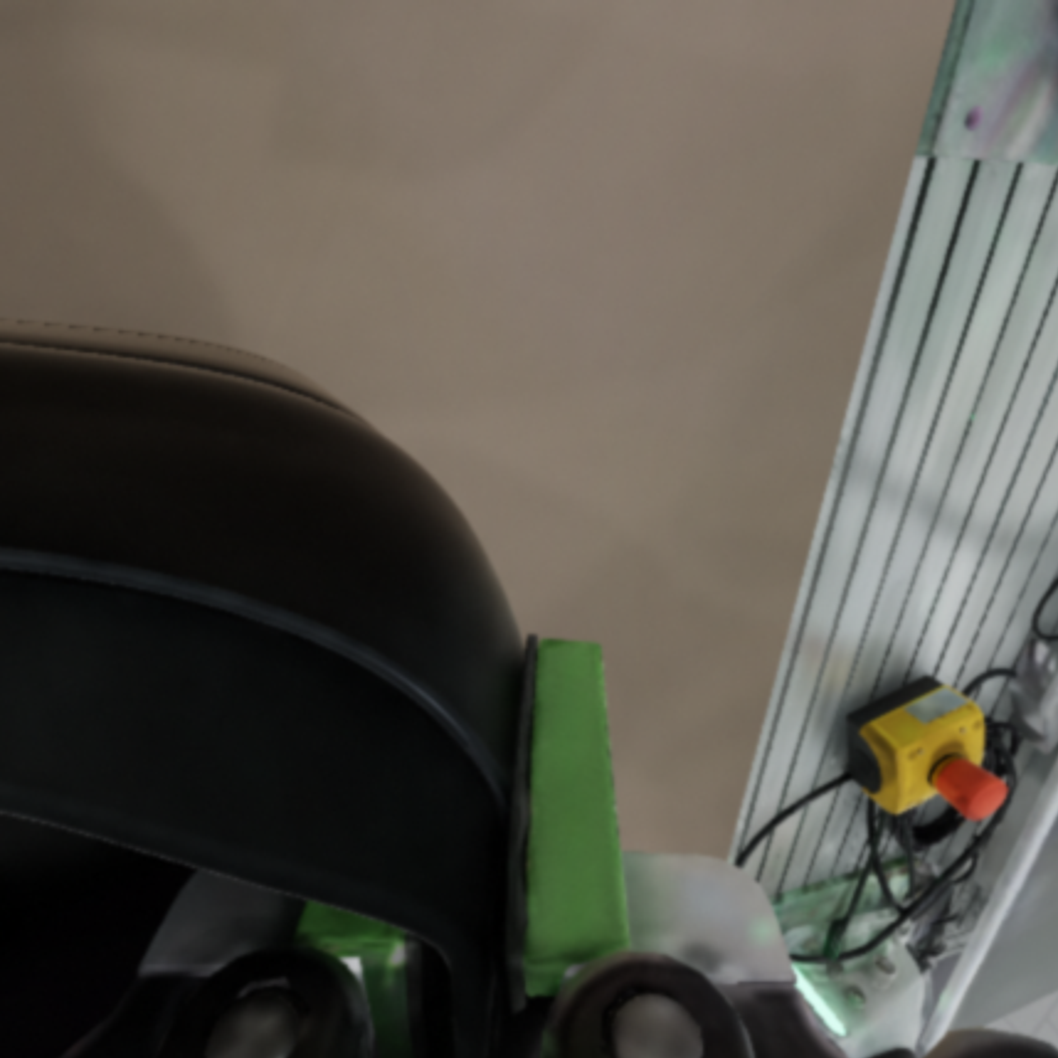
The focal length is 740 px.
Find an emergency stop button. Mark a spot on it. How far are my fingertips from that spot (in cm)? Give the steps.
Where the fingertips would meet: pixel (496, 715), depth ≈ 8.7 cm
Emergency stop button: pixel (898, 733), depth ≈ 53.9 cm
Ahead = object depth − fingertip depth = 53.9 − 8.7 = 45.2 cm
Right of the fingertips ≈ 26.3 cm
Down from the fingertips ≈ 8.8 cm
Straight-line distance = √(ahead² + right² + down²) = √(45.2² + 26.3² + 8.8²) = 53.0 cm
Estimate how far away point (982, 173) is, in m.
0.378
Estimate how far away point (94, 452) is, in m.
0.062
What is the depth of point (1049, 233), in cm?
41.1
